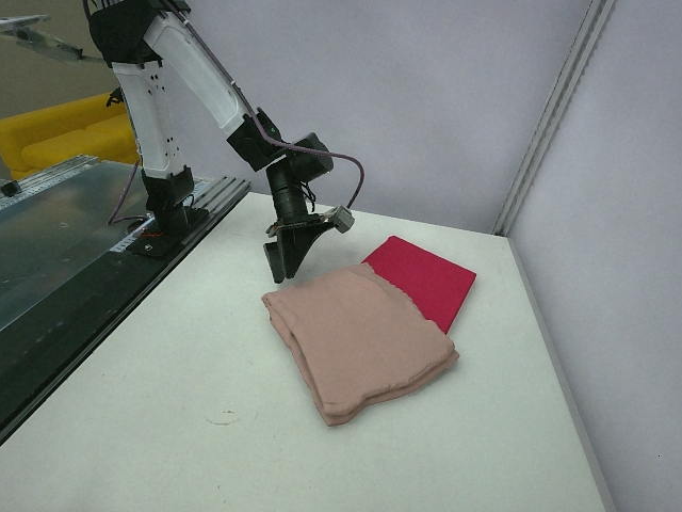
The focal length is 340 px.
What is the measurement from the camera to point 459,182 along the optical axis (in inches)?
35.41

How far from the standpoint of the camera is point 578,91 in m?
0.70

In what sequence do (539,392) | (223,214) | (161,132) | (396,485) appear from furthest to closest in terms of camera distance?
(223,214)
(161,132)
(539,392)
(396,485)

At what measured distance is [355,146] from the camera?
0.90 m

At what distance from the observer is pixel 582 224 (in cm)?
59.3

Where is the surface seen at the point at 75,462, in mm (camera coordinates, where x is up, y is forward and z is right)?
(-237, 383, -305)

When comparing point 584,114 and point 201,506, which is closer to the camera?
point 201,506

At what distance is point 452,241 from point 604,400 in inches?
17.49

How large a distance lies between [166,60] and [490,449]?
2.381 ft

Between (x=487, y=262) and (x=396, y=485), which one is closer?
(x=396, y=485)

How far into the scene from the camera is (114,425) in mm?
419

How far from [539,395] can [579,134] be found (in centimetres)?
50.2

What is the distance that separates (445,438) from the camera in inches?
17.44

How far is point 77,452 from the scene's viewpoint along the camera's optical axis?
1.284 ft

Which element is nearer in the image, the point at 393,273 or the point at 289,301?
the point at 289,301

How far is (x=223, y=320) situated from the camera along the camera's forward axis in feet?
1.86

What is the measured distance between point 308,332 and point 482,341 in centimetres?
30.4

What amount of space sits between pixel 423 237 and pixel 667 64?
494 mm

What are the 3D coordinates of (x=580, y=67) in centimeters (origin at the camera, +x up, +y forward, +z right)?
(38.0, 67.9, 48.3)

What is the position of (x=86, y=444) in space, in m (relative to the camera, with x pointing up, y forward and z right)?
(-0.225, 0.399, -0.304)

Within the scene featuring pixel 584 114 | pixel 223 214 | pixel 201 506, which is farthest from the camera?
pixel 223 214

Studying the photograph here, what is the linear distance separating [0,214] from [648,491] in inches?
48.32

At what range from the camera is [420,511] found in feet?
1.23
